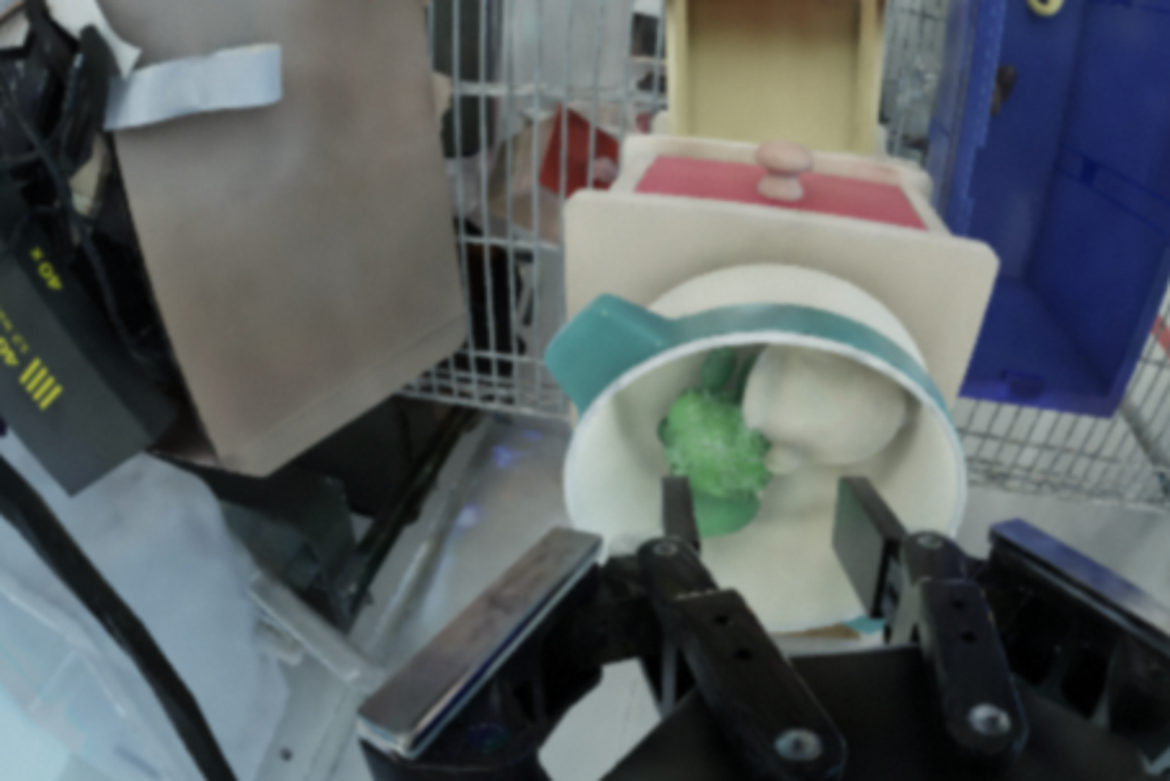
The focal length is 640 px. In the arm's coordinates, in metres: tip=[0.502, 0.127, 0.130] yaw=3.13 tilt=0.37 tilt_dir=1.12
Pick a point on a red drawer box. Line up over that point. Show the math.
Red drawer box: at (743, 27)
Going straight down, the gripper lands at: (764, 407)
Gap right in the picture ≈ -0.021 m
Gap up in the picture ≈ 0.110 m
Picture right, in the arm's axes = (cos(yaw), sin(yaw)) = (cos(3.13), sin(3.13)) = (-1.000, 0.012)
Picture up, in the arm's axes = (-sin(yaw), cos(yaw)) = (-0.012, -1.000)
Move = gap right * picture right + gap up * picture up = -0.021 * (-1.000, 0.012) + 0.110 * (-0.012, -1.000) = (0.020, -0.110) m
Goal = tip + move = (0.502, 0.127) + (0.020, -0.110) = (0.522, 0.017) m
Length of the move = sqrt(0.020^2 + (-0.110)^2) = 0.112 m
Lined up to begin with (within 0.02 m)? 0.112 >= 0.02, so no
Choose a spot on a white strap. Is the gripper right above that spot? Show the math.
White strap: at (261, 70)
Going straight down, the gripper lands at: (764, 407)
Gap right in the picture ≈ -0.251 m
Gap up in the picture ≈ 0.110 m
Picture right, in the arm's axes = (cos(yaw), sin(yaw)) = (cos(3.13), sin(3.13)) = (-1.000, 0.012)
Picture up, in the arm's axes = (-sin(yaw), cos(yaw)) = (-0.012, -1.000)
Move = gap right * picture right + gap up * picture up = -0.251 * (-1.000, 0.012) + 0.110 * (-0.012, -1.000) = (0.250, -0.113) m
Goal = tip + move = (0.502, 0.127) + (0.250, -0.113) = (0.752, 0.014) m
Length of the move = sqrt(0.250^2 + (-0.113)^2) = 0.274 m
Lined up (within 0.02 m)? 0.274 >= 0.02, so no
